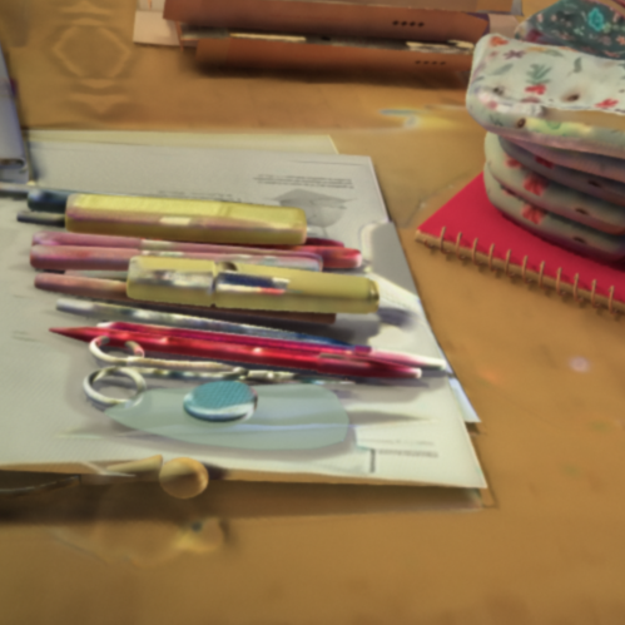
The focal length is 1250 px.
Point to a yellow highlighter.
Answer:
(284, 294)

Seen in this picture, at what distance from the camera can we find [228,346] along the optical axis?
55.1 cm

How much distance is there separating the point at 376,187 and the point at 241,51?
184mm

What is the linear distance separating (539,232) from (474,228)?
3.5 centimetres

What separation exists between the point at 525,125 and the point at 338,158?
0.487ft

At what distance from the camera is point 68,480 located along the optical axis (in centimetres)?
46.5

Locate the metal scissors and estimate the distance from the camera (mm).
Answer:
[212, 371], 538 mm

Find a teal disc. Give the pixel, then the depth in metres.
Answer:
[206, 403], 0.509 metres

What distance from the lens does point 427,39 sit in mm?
880

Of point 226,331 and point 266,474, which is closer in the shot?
point 266,474

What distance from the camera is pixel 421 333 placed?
1.943 feet

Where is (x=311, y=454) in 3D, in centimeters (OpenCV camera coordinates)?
(-0.1, 5.7, 50.2)

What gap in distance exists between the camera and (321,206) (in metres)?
0.697

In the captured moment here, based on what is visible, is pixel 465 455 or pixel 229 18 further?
pixel 229 18

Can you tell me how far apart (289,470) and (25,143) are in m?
0.320

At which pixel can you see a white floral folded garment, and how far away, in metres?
(604, 118), 0.617 metres

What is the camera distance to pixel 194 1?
823 mm

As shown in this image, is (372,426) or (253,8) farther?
(253,8)

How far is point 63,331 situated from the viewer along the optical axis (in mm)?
548

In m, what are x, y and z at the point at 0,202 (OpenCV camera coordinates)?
(-0.163, -0.057, 0.652)

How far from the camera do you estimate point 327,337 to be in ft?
1.864
